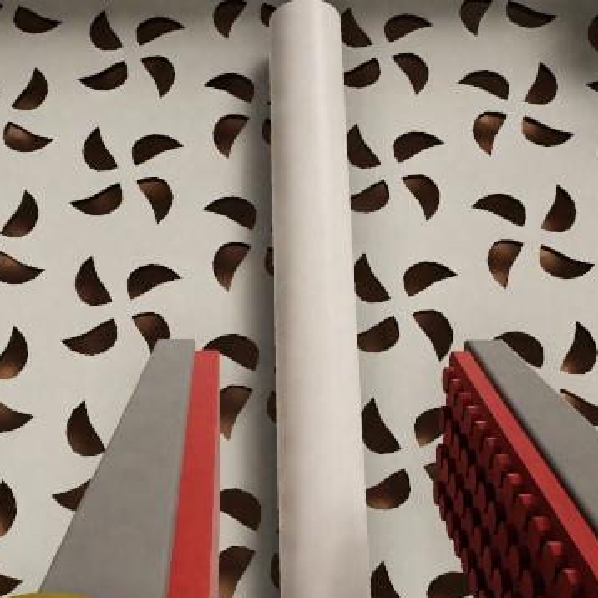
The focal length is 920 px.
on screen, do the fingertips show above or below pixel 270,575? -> above
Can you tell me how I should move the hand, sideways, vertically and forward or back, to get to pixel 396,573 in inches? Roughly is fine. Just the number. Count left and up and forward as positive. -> [+0, -1, +0]
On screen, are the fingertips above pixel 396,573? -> yes
